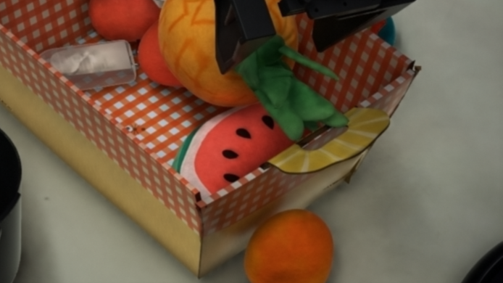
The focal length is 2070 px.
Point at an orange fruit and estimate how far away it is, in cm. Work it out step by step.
Location: (288, 249)
Opposite edges: (247, 247), (333, 247)
Size in pixels = 333 - 247 = 86 px
True size ≈ 5.3 cm
Distance = focal length × true size / size in pixels = 2070 × 5.3 / 86 = 127.6 cm
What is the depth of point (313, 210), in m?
1.33
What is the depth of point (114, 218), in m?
1.32
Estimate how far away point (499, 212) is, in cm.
133.6
